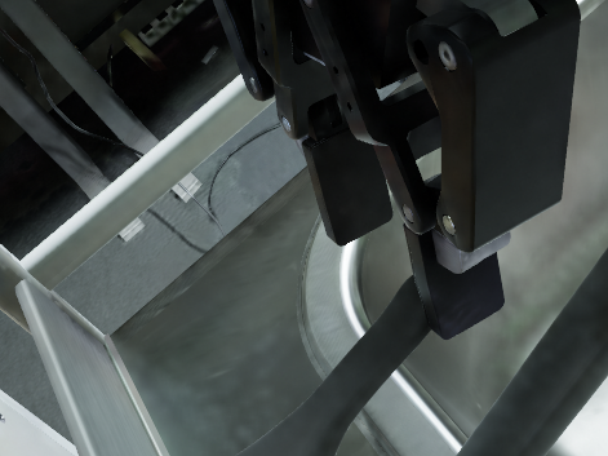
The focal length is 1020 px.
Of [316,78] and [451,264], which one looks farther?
[316,78]

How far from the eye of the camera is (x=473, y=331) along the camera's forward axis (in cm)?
56.8

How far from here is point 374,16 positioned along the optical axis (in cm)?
22.0

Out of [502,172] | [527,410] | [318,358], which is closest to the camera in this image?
[502,172]

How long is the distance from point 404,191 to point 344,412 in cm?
7.8

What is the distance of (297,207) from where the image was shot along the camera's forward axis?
54.1 centimetres

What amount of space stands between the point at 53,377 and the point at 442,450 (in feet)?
0.56

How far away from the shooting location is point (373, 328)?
29.8cm

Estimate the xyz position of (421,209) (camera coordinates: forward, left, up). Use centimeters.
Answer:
(24.0, -2.8, 0.4)

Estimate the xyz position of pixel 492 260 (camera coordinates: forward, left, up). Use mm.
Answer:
(268, -50, -9)

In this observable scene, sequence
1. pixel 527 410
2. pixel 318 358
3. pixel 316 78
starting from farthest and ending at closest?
pixel 318 358, pixel 527 410, pixel 316 78

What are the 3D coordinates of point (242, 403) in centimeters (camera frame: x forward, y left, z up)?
(47.0, 2.8, -8.1)

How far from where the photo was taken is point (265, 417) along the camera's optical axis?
457mm

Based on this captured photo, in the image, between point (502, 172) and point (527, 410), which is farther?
point (527, 410)

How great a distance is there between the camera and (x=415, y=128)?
0.779 ft

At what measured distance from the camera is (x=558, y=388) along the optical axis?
0.30m

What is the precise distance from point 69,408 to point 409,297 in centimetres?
19.2

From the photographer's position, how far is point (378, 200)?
0.32m

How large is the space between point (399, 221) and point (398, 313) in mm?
230

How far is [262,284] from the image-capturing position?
51.6cm

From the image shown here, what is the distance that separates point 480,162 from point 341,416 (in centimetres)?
10.9

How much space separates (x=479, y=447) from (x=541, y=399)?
3.0cm

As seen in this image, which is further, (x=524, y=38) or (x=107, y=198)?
(x=107, y=198)
